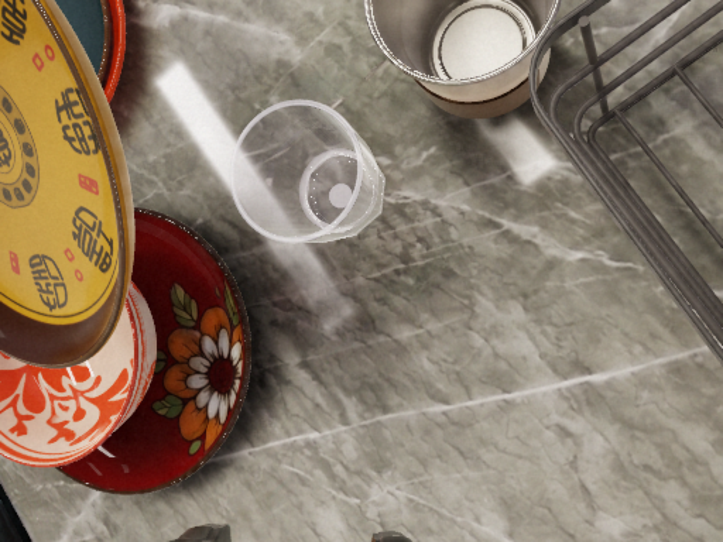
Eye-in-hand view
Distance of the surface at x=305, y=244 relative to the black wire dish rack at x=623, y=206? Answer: 17.4 cm
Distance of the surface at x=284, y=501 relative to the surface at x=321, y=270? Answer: 12.8 cm
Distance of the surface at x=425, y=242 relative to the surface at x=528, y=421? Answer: 10.3 cm
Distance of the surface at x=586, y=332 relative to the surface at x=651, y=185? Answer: 7.6 cm
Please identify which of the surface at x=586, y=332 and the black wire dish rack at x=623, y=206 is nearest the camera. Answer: the black wire dish rack at x=623, y=206
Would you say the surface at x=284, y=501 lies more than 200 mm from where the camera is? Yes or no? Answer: yes
